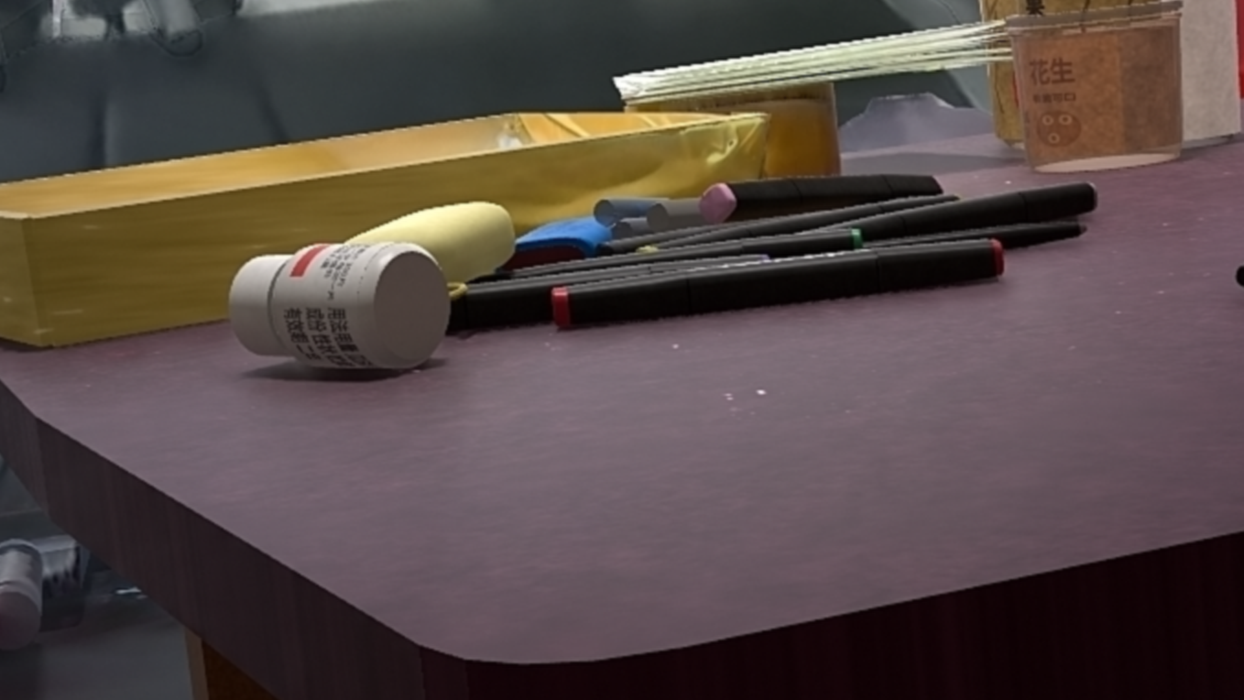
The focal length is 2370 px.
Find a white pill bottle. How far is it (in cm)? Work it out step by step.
Location: (389, 321)
Edge pixels: (271, 305), (450, 305)
Span in the image = 450 - 271 = 179 px
Actual span ≈ 5.2 cm
Distance from the camera = focal length · actual span / span in the image = 2370 · 5.2 / 179 = 68.8 cm
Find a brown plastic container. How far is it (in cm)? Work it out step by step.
Location: (1094, 116)
Edge pixels: (1018, 96), (1181, 79)
Span in the image = √((1181 - 1018)² + (96 - 79)²) = 164 px
Actual span ≈ 7.3 cm
Distance from the camera = focal length · actual span / span in the image = 2370 · 7.3 / 164 = 105.5 cm
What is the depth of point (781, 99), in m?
1.145
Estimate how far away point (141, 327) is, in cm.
84.3
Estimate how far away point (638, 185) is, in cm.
93.4
